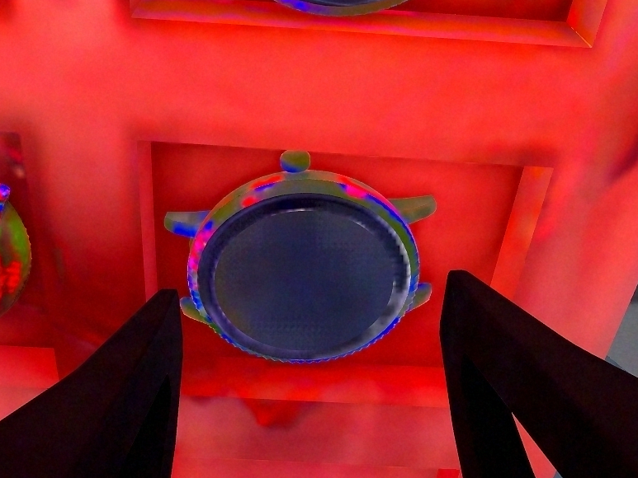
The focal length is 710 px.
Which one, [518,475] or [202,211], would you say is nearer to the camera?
[518,475]

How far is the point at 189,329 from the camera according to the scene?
151mm

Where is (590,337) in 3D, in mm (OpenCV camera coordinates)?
(52, 19, 140)

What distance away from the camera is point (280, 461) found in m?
0.18

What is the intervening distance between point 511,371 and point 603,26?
52 mm

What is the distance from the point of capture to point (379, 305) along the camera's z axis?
0.13m

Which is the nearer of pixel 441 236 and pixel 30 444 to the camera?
pixel 30 444

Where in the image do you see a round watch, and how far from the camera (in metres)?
(291, 303), 0.133 metres

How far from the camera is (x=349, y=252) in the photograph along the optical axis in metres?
0.13

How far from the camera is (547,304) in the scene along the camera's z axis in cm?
13.4

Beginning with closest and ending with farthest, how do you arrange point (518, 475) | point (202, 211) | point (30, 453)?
1. point (30, 453)
2. point (518, 475)
3. point (202, 211)

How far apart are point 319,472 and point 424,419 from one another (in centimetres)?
4.0

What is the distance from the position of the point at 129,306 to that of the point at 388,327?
49 millimetres

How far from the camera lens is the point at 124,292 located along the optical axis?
0.426ft

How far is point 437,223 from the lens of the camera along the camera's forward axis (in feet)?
0.45

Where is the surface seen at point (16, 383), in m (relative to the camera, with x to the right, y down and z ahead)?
(-0.062, 0.030, 0.144)

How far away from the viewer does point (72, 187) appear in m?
0.12

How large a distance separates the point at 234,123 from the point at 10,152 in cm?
4.5
